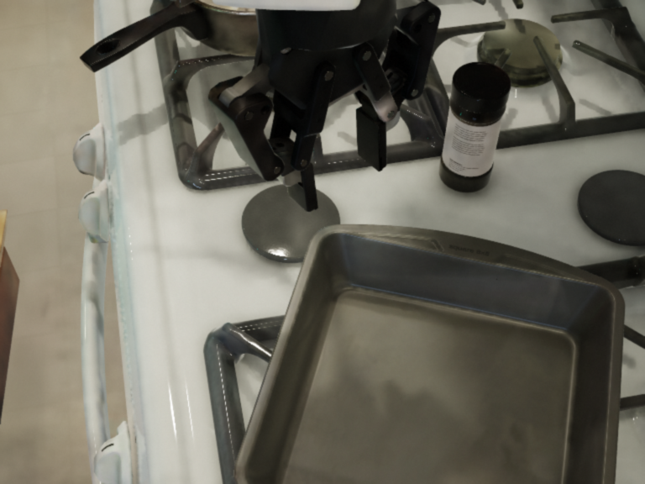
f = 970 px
1. I want to know how far the spot at (6, 347) is from the spot at (291, 176). Report lengths in inches.
18.1
2. I want to know how far the black lidded spice shaker near (474, 160) is from the stove knob near (94, 141). Report lengths in inches.
14.3
3. I want to know how far the oven door handle near (89, 326) is from the spot at (519, 402). Report lengths in inches.
16.9
4. I want to know how far the spot at (18, 481) is from the burner grate near (168, 58). Report lengths in inches.
39.1
5. I want to know how far the spot at (1, 393) is from the spot at (424, 367). Report lengths in inches.
16.3
6. How much further away from here is the black lidded spice shaker near (474, 160) than the spot at (519, 402), in inches?
5.2
